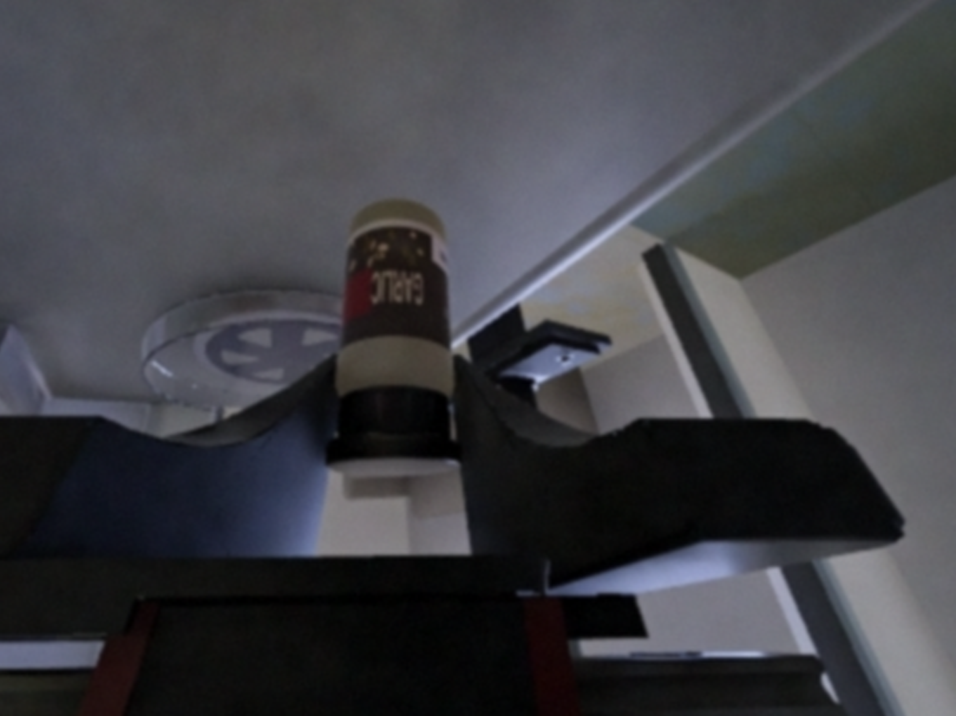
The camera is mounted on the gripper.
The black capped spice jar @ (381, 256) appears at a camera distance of 0.138 metres.
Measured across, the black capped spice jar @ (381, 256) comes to 0.037 metres.
